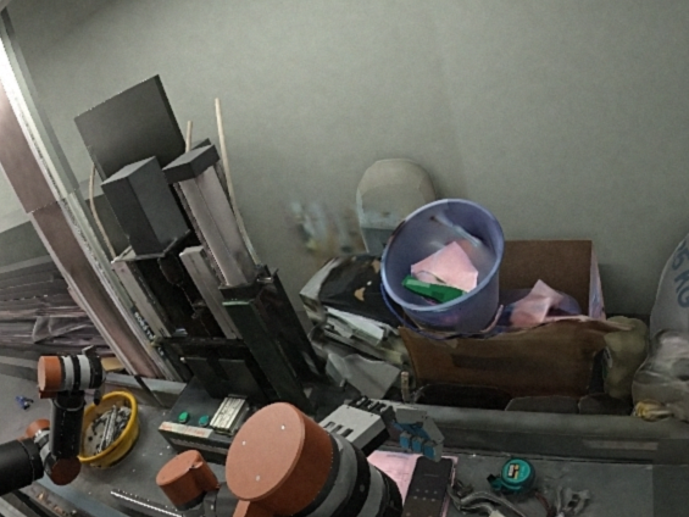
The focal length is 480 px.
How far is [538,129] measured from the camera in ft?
2.82

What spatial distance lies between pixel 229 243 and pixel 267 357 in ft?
0.75

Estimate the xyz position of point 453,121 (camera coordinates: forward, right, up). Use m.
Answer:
(0.923, 0.205, 0.277)

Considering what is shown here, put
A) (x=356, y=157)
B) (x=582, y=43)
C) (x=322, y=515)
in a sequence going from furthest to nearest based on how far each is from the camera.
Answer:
(x=356, y=157) → (x=582, y=43) → (x=322, y=515)

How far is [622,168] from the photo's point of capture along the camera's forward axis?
823 millimetres

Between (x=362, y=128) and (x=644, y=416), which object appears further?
(x=362, y=128)

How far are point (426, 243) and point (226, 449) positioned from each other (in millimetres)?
598

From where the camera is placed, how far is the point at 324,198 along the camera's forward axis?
115.2 centimetres

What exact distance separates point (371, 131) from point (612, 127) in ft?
1.59

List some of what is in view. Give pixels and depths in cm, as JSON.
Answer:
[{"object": "blue bucket", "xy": [406, 240], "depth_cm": 89.8}, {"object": "pink paper", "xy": [529, 311], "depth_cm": 73.8}, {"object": "teal tape measure", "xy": [514, 479], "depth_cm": 70.3}]

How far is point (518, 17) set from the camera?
0.76m

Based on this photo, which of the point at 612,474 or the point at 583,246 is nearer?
the point at 612,474

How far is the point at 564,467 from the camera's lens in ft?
2.38

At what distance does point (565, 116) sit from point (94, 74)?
1.20 meters

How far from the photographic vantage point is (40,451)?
90.3 cm

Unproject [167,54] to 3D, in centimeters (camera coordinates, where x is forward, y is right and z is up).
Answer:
(107.9, -44.4, 50.6)

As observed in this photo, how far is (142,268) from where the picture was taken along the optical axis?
967 mm

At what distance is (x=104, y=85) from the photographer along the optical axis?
1.21m
